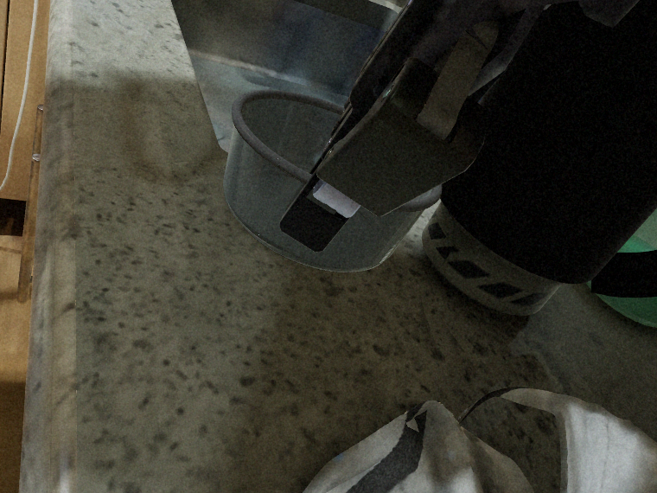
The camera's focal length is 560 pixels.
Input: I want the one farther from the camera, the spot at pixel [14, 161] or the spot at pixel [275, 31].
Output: spot at pixel [14, 161]
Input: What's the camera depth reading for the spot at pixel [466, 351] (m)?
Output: 0.281
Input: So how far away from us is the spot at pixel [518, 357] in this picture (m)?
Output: 0.295
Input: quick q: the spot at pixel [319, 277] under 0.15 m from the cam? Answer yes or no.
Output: no
